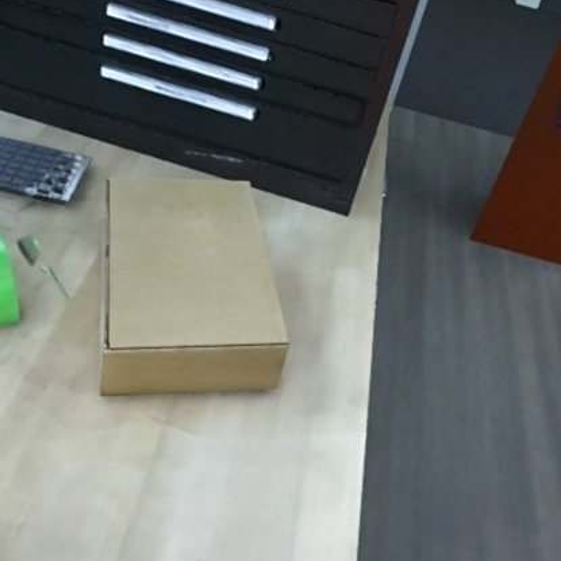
Prompt: Between the spot at [253, 327] and the spot at [177, 108], which is at greater depth?
Response: spot at [177, 108]

Prompt: please estimate depth for the brown cardboard box at [208, 307]
I need it in centimetres. Digits only.
Response: 92.1

Prompt: how far is it the brown cardboard box at [208, 307] to the spot at [375, 20]
I need it in centimetres. Digits only.
Response: 47.6

Prompt: the depth at the spot at [375, 83]? I need it in centimetres. Digits only.
Response: 110.5

Prompt: What's the depth of the spot at [204, 80] in this frame? I need it in centimetres. Digits only.
Response: 116.4

